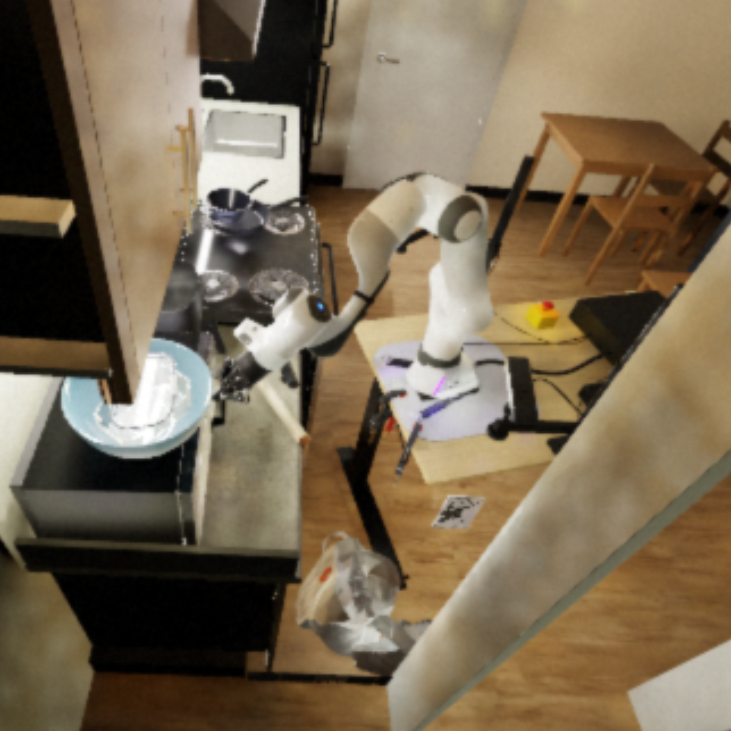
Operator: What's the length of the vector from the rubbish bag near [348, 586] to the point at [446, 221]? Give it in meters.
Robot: The real-world distance between the rubbish bag near [348, 586] and the point at [446, 221] is approximately 1.18m.
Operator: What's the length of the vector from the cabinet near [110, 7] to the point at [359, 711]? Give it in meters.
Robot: The real-world distance between the cabinet near [110, 7] and the point at [359, 711] is approximately 2.03m.
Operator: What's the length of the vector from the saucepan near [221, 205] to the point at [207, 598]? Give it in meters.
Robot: The real-world distance between the saucepan near [221, 205] and the point at [207, 598] is approximately 1.50m.
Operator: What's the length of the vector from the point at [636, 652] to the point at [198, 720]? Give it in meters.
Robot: The real-world distance between the point at [636, 652] and the point at [198, 720] is approximately 1.64m.
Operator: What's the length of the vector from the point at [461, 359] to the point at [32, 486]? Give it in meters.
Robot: The real-world distance between the point at [461, 359] and the point at [32, 486] is approximately 1.21m.
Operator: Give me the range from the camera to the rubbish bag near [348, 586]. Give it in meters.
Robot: The rubbish bag near [348, 586] lies at roughly 1.72m from the camera.
